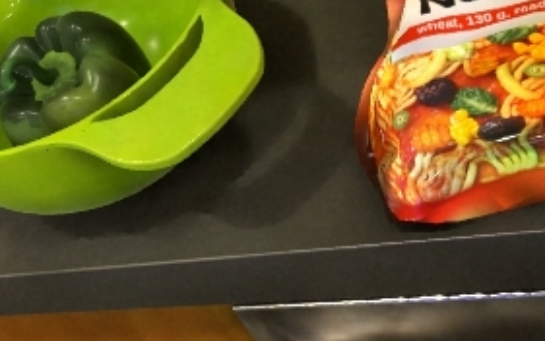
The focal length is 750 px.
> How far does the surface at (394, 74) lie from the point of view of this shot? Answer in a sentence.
Relative to the camera, the surface at (394, 74) sits at a depth of 34.0 cm.
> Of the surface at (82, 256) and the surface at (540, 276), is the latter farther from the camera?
No.
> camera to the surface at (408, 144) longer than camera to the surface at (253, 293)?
No.
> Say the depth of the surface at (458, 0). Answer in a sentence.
The surface at (458, 0) lies at roughly 34.6 cm from the camera.
